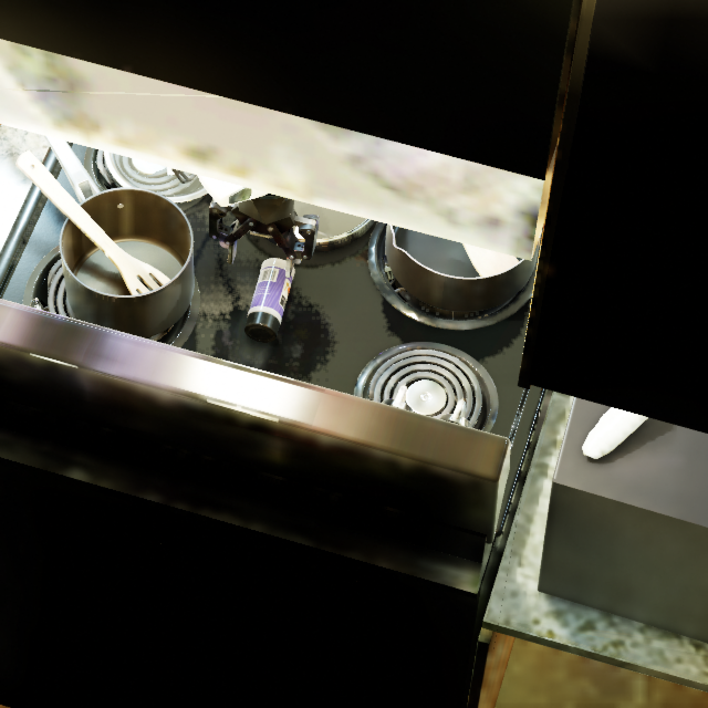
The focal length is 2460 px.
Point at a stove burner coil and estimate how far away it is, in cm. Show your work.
Position in the image: (433, 405)
Endpoints: (378, 368), (482, 396)
Size in the image = √((482 - 378)² + (396 - 368)²) = 108 px
Real size ≈ 14.2 cm
Distance from the camera = focal length × real size / size in the image = 2460 × 14.2 / 108 = 323.4 cm
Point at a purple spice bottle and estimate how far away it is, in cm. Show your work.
Position in the image: (274, 289)
Endpoints: (256, 284), (288, 293)
Size in the image = √((288 - 256)² + (293 - 284)²) = 33 px
Real size ≈ 4.4 cm
Distance from the camera = focal length × real size / size in the image = 2460 × 4.4 / 33 = 328.0 cm
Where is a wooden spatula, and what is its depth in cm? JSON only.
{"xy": [59, 199], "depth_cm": 320.5}
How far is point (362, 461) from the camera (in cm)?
289.7
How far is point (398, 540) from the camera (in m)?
3.02
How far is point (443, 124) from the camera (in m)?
2.27
